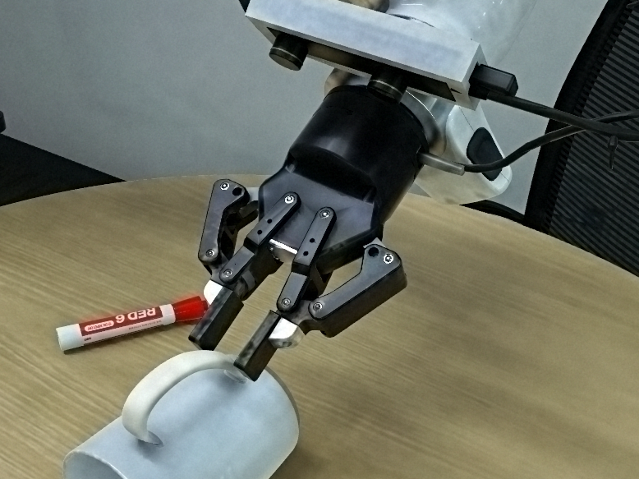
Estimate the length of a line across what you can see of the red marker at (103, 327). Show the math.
True size ~ 9.2 cm
Endpoints: (58, 339), (174, 310)
Size in pixels = sqrt((174 - 58)**2 + (339 - 310)**2) = 120 px
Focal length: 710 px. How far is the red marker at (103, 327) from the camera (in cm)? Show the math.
Distance from the camera = focal length * true size / size in pixels = 710 * 9.2 / 120 = 54.4 cm
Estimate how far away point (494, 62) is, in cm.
46.1
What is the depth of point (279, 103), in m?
1.635
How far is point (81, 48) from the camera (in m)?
1.850
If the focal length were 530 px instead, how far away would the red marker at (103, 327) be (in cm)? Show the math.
Distance from the camera = focal length * true size / size in pixels = 530 * 9.2 / 120 = 40.6 cm
